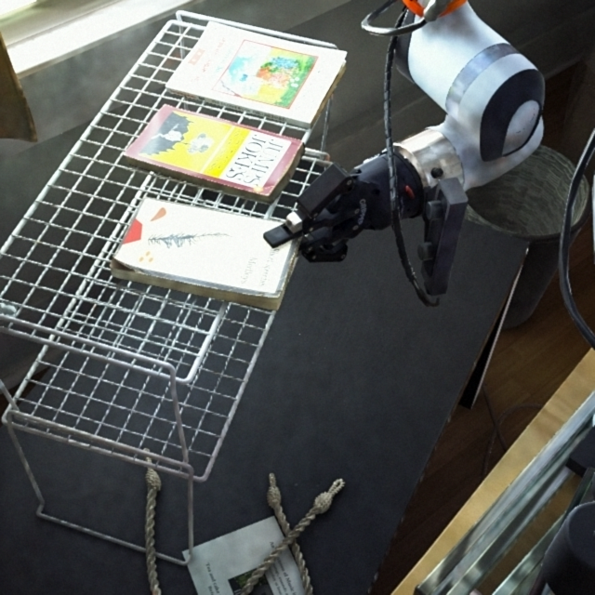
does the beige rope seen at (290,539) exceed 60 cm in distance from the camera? Yes
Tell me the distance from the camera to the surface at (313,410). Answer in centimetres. 127 cm
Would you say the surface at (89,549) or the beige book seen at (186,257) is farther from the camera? The surface at (89,549)
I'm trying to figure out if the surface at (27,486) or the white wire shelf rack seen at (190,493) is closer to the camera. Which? The white wire shelf rack seen at (190,493)
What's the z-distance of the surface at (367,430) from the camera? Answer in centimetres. 125 cm
